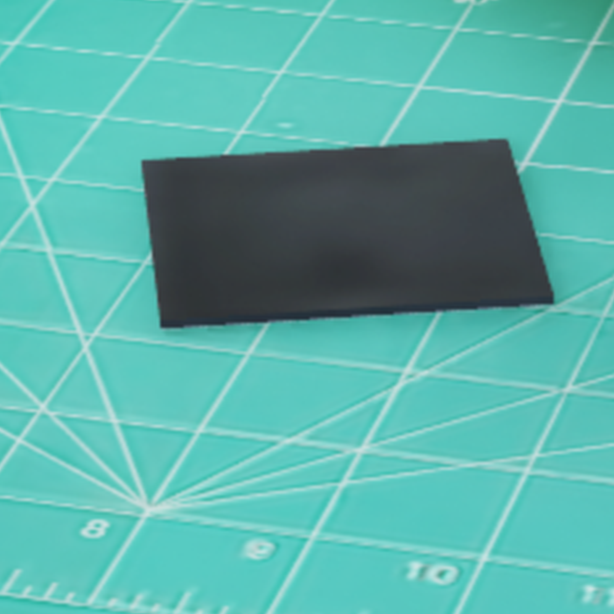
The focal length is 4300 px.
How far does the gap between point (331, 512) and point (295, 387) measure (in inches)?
1.52

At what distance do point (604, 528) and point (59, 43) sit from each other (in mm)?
196

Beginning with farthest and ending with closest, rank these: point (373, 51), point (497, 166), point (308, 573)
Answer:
point (373, 51) > point (497, 166) > point (308, 573)

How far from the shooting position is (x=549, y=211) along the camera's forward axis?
715mm

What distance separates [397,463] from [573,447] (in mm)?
27

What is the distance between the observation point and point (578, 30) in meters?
0.780

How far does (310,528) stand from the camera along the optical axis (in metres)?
0.627

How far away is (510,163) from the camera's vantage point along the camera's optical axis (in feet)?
2.379

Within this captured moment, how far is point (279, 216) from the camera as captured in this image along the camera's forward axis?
0.710 metres

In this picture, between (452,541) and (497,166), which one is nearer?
(452,541)

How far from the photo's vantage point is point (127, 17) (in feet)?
2.590

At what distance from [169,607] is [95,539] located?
2.2 centimetres

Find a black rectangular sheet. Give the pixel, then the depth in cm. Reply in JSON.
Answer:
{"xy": [486, 255], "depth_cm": 69.6}

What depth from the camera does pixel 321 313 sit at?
0.681 metres

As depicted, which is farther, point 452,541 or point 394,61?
point 394,61

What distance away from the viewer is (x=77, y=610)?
0.608 meters

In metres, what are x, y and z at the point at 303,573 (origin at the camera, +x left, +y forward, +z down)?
(0.001, 0.616, 0.038)

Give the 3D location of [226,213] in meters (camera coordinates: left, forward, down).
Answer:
(0.013, 0.711, -0.015)
